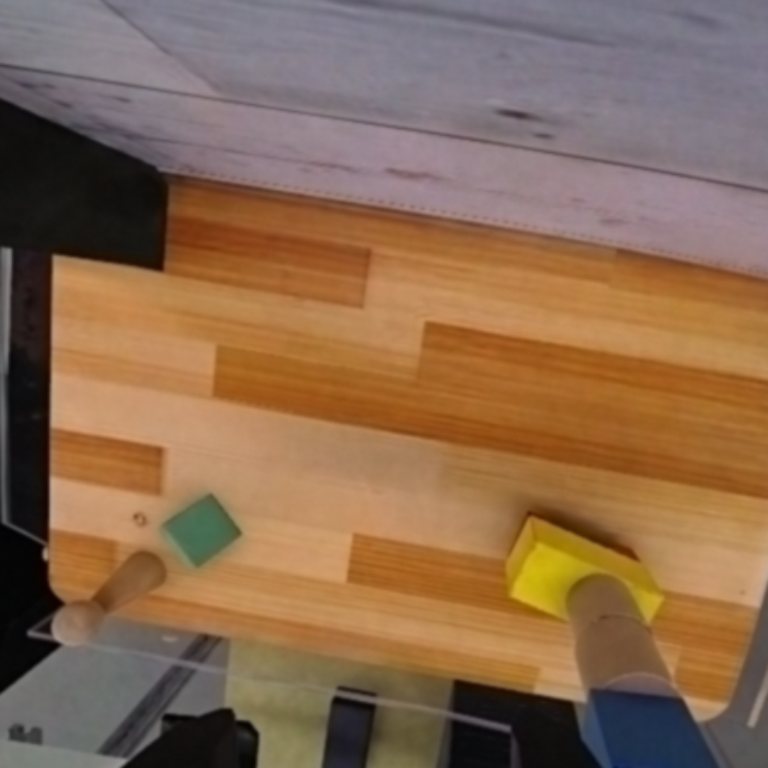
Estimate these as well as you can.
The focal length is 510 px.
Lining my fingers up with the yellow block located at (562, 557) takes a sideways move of 61 mm to the right.
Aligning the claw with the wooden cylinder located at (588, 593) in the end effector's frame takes 69 mm to the right and 11 mm down.
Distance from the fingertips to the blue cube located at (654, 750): 80 mm.
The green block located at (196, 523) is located 211 mm from the end effector's fingertips.
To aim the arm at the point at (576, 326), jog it 76 mm to the right and 99 mm up.
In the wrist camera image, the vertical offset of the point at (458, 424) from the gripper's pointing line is 49 mm up.
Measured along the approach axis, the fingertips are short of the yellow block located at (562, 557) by 114 mm.
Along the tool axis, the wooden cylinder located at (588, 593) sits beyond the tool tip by 101 mm.
